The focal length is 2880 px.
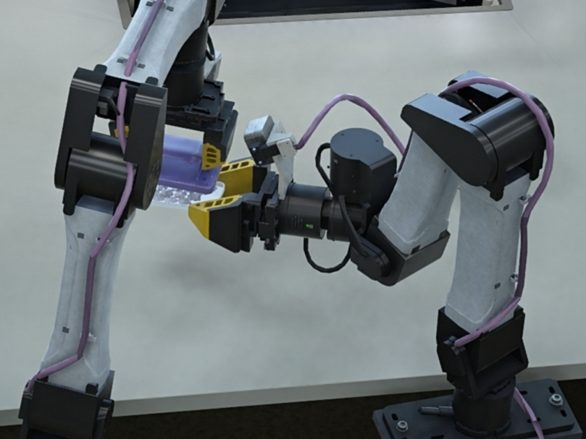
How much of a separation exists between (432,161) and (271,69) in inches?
24.90

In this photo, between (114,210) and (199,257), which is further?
(199,257)

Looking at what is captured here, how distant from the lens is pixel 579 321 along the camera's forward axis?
3230 millimetres

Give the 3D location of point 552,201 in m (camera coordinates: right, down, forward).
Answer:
(0.303, -0.021, 3.371)

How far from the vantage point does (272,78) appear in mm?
3487

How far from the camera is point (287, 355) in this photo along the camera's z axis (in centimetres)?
315.1

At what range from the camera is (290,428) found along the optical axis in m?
4.197

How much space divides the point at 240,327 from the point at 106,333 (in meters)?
0.341

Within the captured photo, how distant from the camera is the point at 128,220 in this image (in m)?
2.789

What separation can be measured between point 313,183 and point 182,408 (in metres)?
0.379

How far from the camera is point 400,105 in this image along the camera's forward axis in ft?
11.391

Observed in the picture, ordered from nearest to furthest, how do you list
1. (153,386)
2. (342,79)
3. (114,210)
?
1. (114,210)
2. (153,386)
3. (342,79)

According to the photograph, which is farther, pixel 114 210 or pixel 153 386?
pixel 153 386

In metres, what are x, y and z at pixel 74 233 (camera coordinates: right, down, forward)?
(-0.212, 0.014, 2.788)

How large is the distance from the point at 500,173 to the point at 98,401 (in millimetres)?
456

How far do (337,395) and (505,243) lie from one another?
34.0 centimetres

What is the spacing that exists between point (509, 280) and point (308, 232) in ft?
0.839

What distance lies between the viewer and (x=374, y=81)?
11.483 ft

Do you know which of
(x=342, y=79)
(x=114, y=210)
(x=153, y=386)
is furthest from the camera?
(x=342, y=79)

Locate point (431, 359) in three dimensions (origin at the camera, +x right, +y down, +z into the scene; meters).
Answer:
(0.152, 0.154, 3.166)

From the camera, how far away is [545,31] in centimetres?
359.9

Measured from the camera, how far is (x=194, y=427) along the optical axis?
418.1 cm
